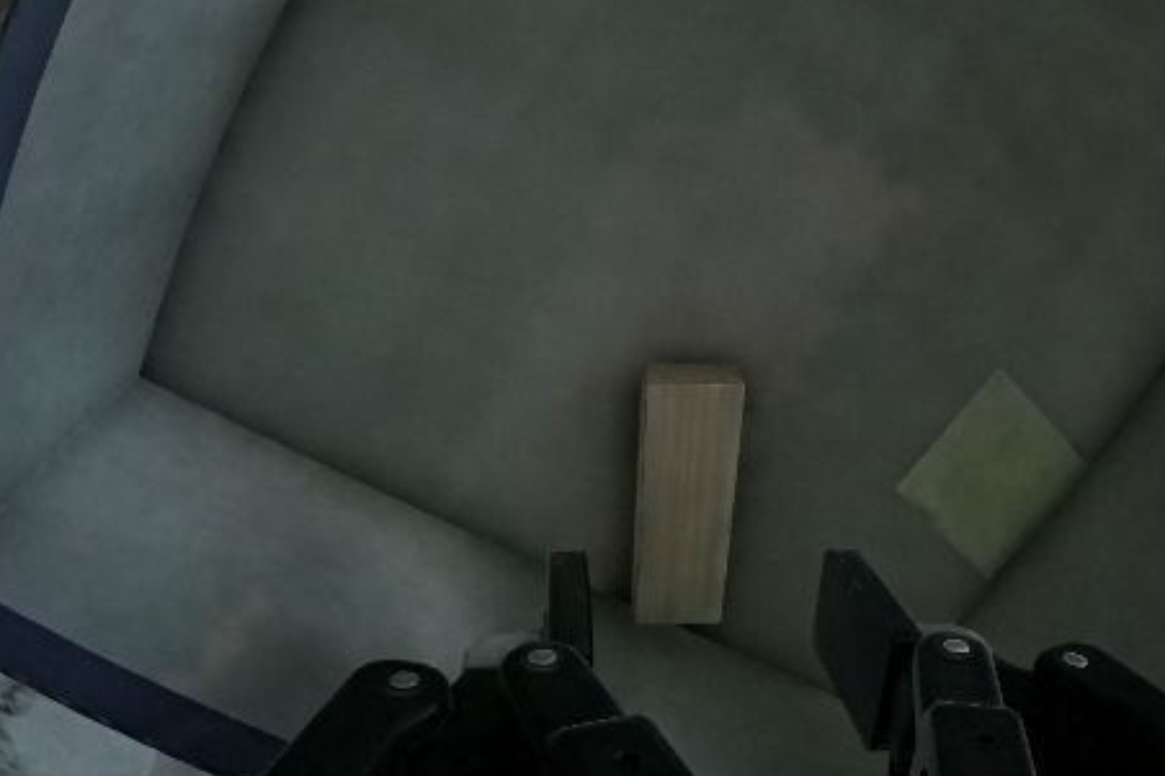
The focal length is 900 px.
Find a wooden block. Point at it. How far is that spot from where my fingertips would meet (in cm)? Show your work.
Where the fingertips would meet: at (701, 590), depth ≈ 17.0 cm
Wooden block: at (694, 519), depth ≈ 23.9 cm
Forward = object depth - fingertip depth = 23.9 - 17.0 = 6.9 cm
Right of the fingertips ≈ 0.6 cm
Down from the fingertips ≈ -1.4 cm
Straight-line distance = sqrt(forward^2 + right^2 + down^2) = sqrt(6.9^2 + 0.6^2 + (-1.4)^2) = 7.1 cm
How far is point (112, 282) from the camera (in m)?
0.177
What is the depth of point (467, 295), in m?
0.222
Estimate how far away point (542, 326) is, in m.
0.227
